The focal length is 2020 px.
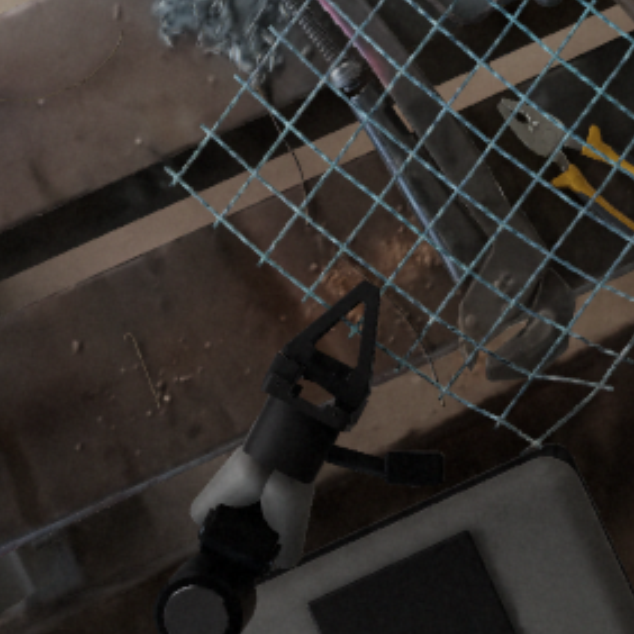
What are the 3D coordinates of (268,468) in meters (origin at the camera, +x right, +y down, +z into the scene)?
(-0.034, 0.106, 1.417)

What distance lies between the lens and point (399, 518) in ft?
7.704

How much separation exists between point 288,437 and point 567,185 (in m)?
0.308

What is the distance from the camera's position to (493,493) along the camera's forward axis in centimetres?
225.8

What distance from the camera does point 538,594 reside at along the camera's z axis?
224.0 cm

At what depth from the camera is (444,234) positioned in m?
1.538

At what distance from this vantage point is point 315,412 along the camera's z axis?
1.383m

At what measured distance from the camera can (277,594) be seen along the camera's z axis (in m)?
2.268

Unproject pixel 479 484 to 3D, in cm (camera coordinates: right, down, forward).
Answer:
(18.5, 19.0, 228.7)

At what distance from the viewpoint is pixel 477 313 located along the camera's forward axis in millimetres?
1523

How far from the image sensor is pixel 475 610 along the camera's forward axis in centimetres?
223.7

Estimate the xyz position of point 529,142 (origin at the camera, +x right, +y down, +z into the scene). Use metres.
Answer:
(0.163, -0.134, 1.539)

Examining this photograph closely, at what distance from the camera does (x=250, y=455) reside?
141.5 centimetres
